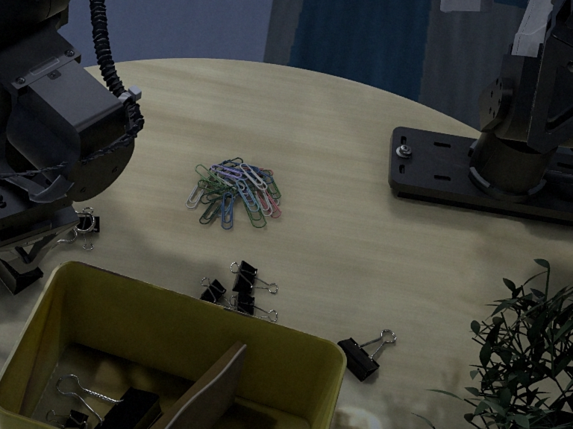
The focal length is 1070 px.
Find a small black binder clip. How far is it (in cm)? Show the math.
Location: (77, 420)
Edges: (45, 419), (87, 419)
Apparent size = 87 - 45 = 42 px
True size ≈ 3.2 cm
Depth = focal length * true size / apparent size = 1070 * 3.2 / 42 = 81.5 cm
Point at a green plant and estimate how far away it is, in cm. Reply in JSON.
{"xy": [543, 321], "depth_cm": 63.6}
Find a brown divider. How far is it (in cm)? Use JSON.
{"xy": [221, 383], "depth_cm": 73.2}
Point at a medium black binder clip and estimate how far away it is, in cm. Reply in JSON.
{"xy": [354, 357], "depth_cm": 81.3}
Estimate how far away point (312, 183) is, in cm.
94.1
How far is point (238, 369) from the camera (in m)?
0.745
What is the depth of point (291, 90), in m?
1.013
